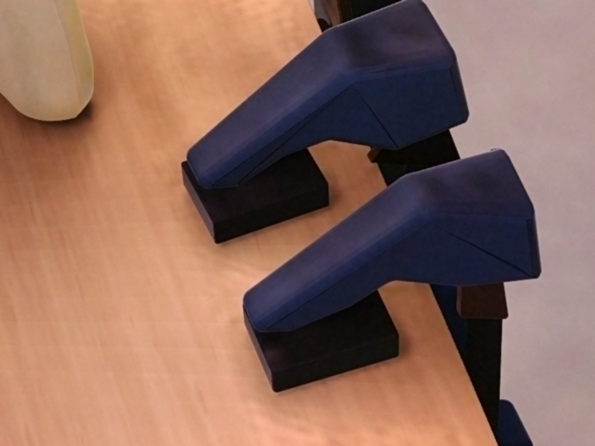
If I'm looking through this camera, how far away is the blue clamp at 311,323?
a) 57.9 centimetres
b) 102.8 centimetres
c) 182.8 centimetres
a) 57.9 centimetres
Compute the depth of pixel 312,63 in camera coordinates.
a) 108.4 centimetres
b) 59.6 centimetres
b) 59.6 centimetres
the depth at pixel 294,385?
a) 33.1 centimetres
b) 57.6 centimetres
b) 57.6 centimetres
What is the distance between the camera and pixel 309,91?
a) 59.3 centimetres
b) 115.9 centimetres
a) 59.3 centimetres
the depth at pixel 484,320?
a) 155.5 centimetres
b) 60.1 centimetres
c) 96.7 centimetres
b) 60.1 centimetres
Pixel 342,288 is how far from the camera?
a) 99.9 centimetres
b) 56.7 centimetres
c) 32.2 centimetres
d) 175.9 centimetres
b) 56.7 centimetres
